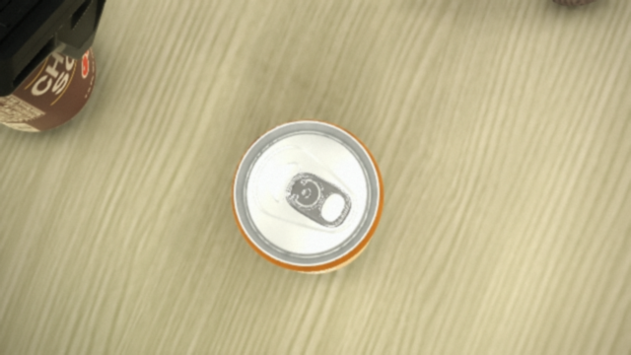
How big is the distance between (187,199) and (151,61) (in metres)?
0.069

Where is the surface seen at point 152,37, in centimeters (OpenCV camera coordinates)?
(-7.8, -6.7, 49.2)

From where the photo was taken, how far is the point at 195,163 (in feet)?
1.593

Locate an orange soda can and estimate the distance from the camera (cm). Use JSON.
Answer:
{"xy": [291, 197], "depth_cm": 37.8}

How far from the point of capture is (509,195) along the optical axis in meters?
0.480

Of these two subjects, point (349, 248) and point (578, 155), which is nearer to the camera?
point (349, 248)

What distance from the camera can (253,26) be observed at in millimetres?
492

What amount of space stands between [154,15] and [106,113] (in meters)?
0.053

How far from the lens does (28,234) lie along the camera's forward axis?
484 mm

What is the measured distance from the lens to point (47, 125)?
472 millimetres

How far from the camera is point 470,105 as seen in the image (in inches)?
19.07

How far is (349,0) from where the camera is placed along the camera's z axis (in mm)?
491

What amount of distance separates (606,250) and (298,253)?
17.1 centimetres

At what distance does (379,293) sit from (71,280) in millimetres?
144

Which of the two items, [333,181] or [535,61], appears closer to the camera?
[333,181]

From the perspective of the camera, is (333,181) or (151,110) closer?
(333,181)

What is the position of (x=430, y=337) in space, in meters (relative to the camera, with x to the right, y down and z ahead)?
(0.053, 0.074, 0.474)

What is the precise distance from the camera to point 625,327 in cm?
47.2
